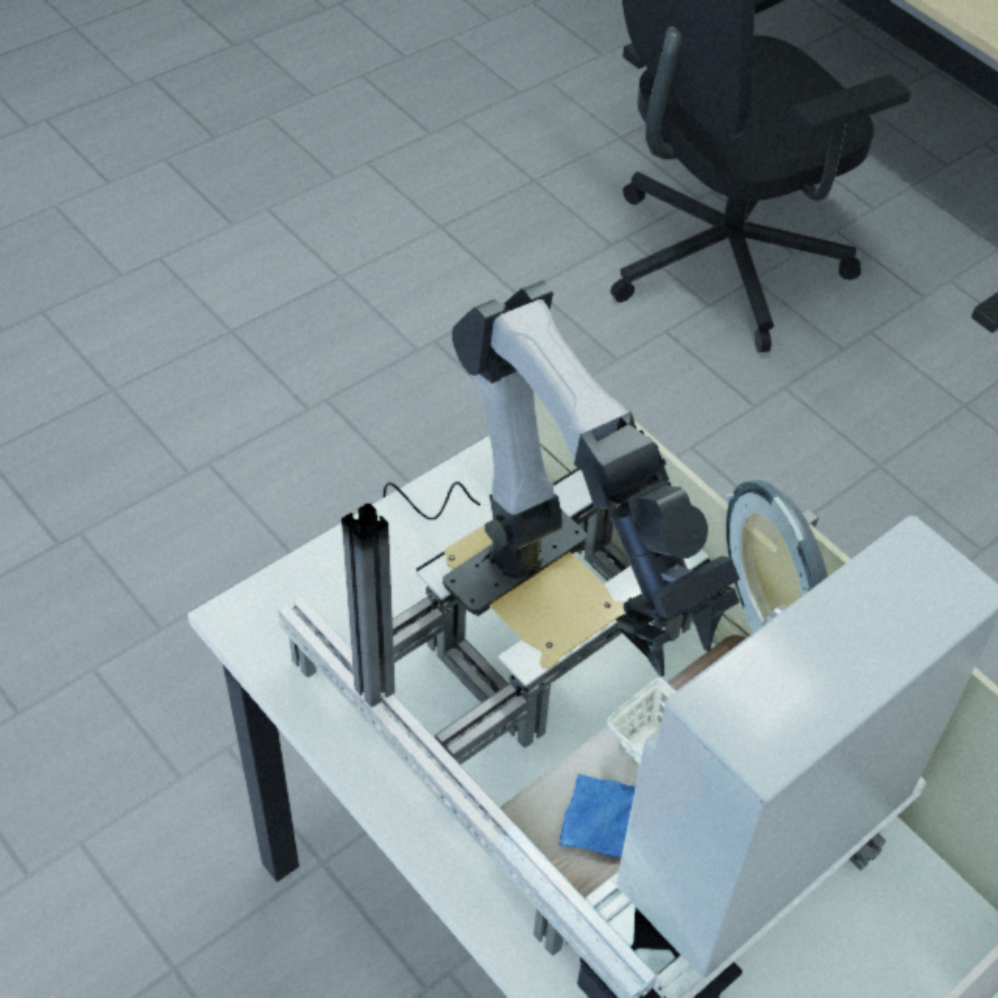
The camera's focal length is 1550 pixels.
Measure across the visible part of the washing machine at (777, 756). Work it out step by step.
True span ≈ 56.7 cm
Opposite edges: (623, 894), (985, 572)
Span in pixels = √((985 - 623)² + (894 - 572)²) = 484 px
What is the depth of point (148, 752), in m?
2.903
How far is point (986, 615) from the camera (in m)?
1.614
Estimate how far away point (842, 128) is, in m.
3.265
